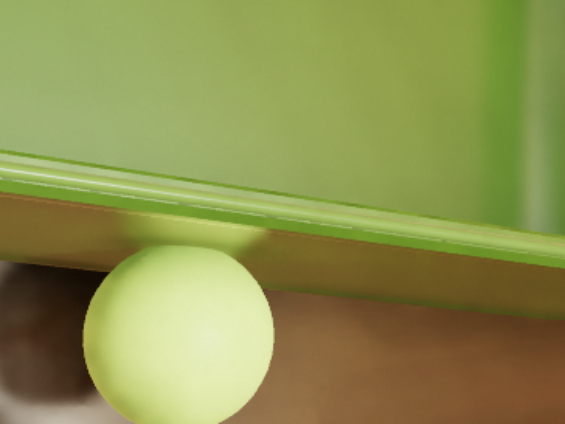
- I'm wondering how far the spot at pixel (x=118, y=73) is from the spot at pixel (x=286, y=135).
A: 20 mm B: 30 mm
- B
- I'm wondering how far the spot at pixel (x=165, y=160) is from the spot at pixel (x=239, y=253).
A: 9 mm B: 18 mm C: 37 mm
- C
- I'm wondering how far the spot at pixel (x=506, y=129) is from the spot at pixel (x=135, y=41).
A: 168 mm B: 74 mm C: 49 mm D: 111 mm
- B
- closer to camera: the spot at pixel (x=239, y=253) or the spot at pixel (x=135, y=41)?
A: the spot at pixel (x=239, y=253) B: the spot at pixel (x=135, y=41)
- A
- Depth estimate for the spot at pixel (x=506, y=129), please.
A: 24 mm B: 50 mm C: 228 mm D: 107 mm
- C
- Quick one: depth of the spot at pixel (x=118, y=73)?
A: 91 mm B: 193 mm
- B
